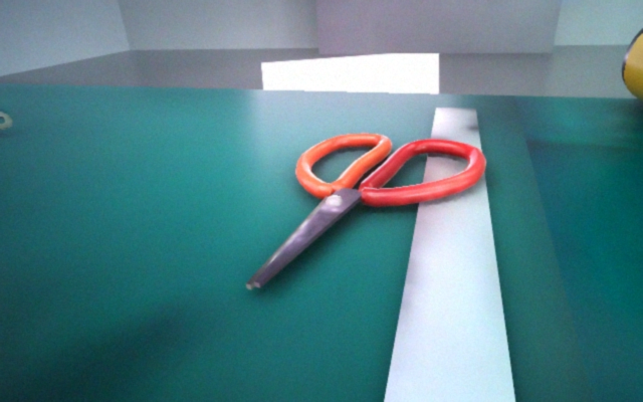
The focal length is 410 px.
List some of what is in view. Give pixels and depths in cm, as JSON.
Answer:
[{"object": "scissors", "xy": [336, 207], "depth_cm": 17.5}]

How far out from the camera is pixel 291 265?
0.501 ft

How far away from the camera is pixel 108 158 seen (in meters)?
0.268

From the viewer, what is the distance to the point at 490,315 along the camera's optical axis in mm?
122

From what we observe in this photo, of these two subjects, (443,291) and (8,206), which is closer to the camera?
(443,291)

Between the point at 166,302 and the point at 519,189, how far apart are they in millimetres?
164

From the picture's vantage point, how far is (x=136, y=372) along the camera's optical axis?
113mm

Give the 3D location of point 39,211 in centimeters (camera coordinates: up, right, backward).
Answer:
(-0.5, -14.0, -20.4)

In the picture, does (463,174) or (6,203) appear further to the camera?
(6,203)

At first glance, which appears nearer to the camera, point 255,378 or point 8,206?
point 255,378

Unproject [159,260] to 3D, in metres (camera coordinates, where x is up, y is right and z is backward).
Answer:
(-0.023, -0.063, -0.160)

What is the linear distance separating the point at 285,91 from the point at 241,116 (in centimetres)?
8.8

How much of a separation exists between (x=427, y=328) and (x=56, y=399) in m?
0.101

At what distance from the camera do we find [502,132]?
0.894 ft

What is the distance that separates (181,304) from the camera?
13.7 centimetres

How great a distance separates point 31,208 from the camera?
0.680 ft

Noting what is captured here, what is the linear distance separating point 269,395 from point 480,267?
82mm

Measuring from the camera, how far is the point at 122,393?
10.7 centimetres
